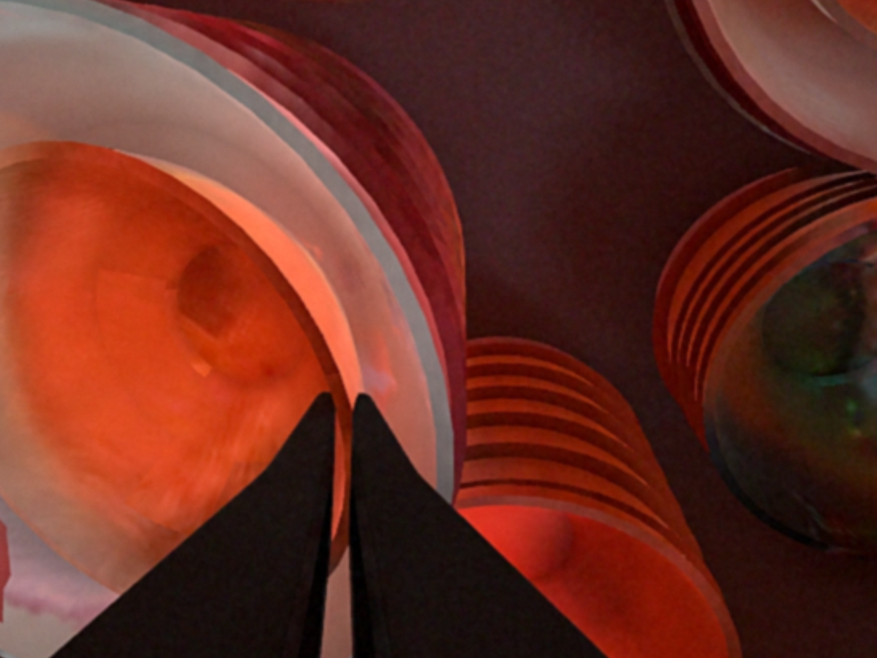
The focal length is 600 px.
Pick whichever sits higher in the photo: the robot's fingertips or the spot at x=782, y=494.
the robot's fingertips
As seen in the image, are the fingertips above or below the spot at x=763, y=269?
below
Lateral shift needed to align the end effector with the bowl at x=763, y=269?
right: 4.3 inches
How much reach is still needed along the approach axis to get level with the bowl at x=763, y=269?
2.1 inches
